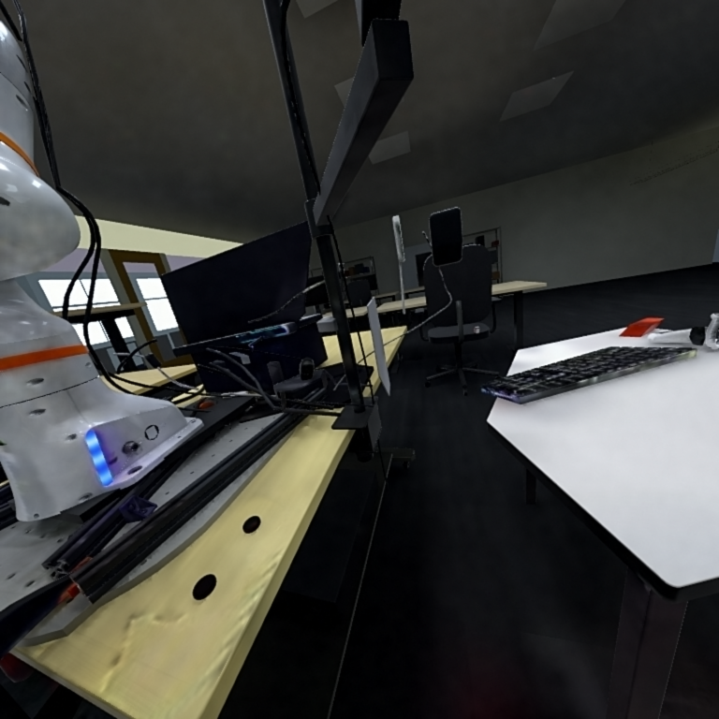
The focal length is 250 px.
Measure how far the spot at (513, 426) and the keyboard at pixel (540, 388) are from each other.
A) 152 millimeters
B) 219 millimeters
A
Measure how far the spot at (623, 473) and the spot at (271, 273) are from each other.
A) 1661 millimeters
B) 472 millimeters
C) 1092 millimeters
D) 718 millimeters
D
Measure how far the spot at (512, 681) and the spot at (126, 509) are from each other.
A) 3837 millimeters
B) 7744 millimeters
C) 1902 millimeters
D) 942 millimeters
D
Measure how far the spot at (265, 592) and the spot at (440, 465) are from each other.
A) 1284 millimeters
B) 2979 millimeters
C) 1955 millimeters
A
Is it the keyboard at pixel (540, 388) or the spot at (126, 509) that's farther from the camera?
A) the keyboard at pixel (540, 388)
B) the spot at (126, 509)
A
What depth would a depth sensor at the camera report for the spot at (271, 273)?
A) 574 millimeters
B) 279 millimeters
A
Please tell me the depth of the spot at (265, 592) as seen from the camera.
A) 441 millimeters
B) 221 millimeters
B
How big is the depth gap between the spot at (512, 681) and the spot at (513, 426)?
A) 101 millimeters
B) 299 millimeters
C) 145 millimeters
D) 208 millimeters
A
